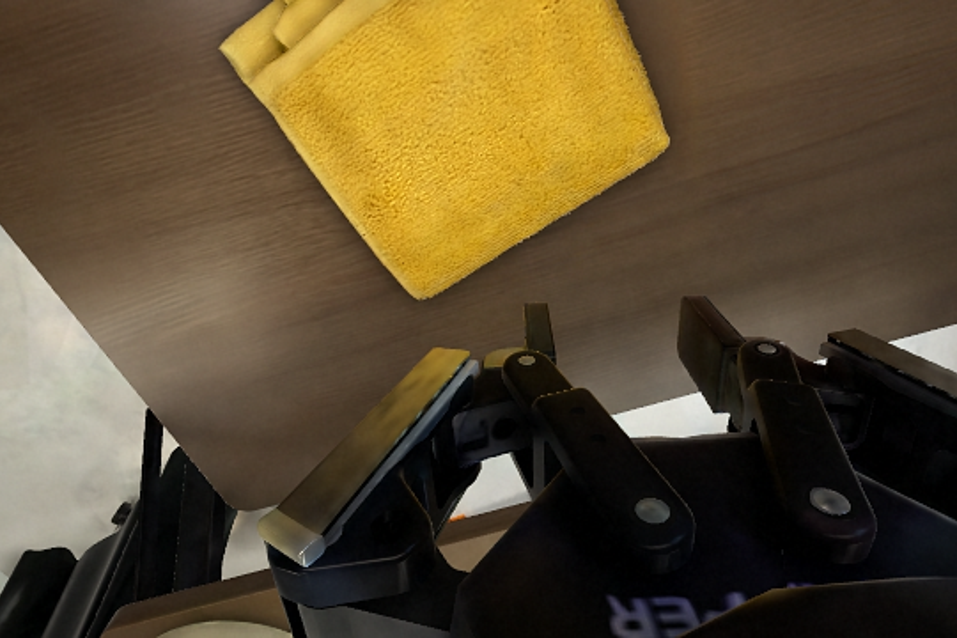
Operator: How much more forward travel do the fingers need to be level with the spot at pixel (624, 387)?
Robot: About 18.1cm along the axis.
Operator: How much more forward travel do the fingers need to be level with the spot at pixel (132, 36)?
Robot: About 16.1cm along the axis.
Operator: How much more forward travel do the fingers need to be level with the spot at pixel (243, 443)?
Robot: About 18.0cm along the axis.
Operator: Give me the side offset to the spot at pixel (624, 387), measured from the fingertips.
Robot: Estimate: 5.0cm right.
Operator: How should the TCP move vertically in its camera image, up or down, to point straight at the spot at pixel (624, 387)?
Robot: Camera frame says down.
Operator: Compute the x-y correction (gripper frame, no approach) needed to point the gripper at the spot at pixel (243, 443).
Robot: Jog 24.0cm left and 17.8cm down.
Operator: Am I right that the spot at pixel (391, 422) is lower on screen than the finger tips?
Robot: Yes.
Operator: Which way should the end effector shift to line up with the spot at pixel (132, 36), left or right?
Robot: Should be left.
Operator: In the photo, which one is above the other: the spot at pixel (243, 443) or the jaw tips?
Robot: The jaw tips appear above the spot at pixel (243, 443) in the photo.
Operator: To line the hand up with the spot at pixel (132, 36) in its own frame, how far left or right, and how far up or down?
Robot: Shift 22.9cm left and 9.5cm up.
